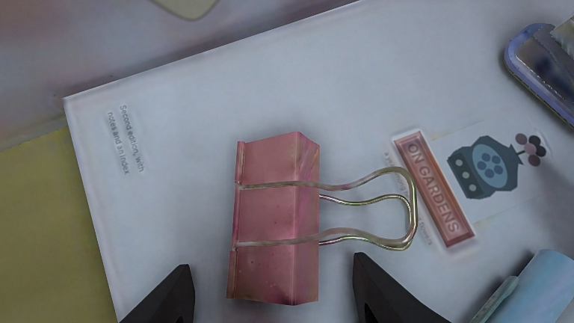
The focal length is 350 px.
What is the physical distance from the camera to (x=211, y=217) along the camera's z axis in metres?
0.123

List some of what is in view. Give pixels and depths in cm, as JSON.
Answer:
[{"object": "pink binder clip", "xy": [284, 260], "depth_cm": 10.4}]

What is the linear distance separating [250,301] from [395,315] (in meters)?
0.055

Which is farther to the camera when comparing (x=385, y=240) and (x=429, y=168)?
(x=429, y=168)

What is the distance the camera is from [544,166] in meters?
0.129

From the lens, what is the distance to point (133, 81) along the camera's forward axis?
0.136 metres

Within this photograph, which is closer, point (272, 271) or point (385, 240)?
point (385, 240)

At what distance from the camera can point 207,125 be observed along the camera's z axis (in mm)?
132

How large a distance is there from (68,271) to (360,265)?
0.346ft

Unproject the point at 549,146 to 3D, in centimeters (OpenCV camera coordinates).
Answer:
(9.7, -0.5, 13.1)

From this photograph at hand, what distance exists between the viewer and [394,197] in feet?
0.403

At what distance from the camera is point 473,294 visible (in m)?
0.117

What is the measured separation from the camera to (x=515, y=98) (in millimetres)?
136

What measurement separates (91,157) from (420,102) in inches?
4.87

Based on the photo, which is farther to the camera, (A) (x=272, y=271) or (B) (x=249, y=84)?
(B) (x=249, y=84)

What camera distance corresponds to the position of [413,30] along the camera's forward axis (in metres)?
0.144

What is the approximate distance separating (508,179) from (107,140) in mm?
146

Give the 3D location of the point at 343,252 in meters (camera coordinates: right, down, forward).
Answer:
(0.019, 0.031, 0.120)
